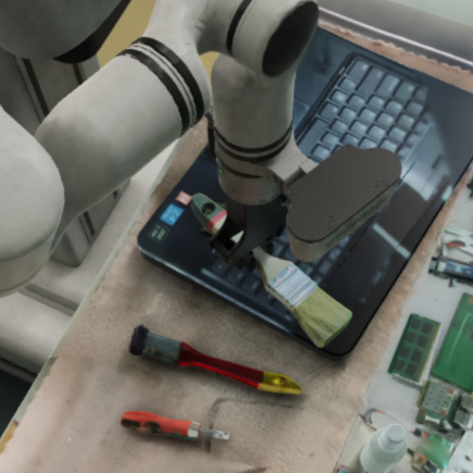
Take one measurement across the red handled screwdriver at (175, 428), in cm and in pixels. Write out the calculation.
True size ≈ 10.7 cm
Edges: (121, 417), (230, 439)
Size in the image = sqrt((230 - 121)^2 + (439 - 417)^2) = 111 px
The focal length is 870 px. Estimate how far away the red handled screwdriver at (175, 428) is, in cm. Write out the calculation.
Distance = focal length * true size / size in the image = 870 * 10.7 / 111 = 83.9 cm
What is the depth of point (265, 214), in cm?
75.0
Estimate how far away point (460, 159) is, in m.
0.909
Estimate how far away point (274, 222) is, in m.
0.776
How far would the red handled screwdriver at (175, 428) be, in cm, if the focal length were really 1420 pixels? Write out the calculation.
Distance = focal length * true size / size in the image = 1420 * 10.7 / 111 = 136.9 cm
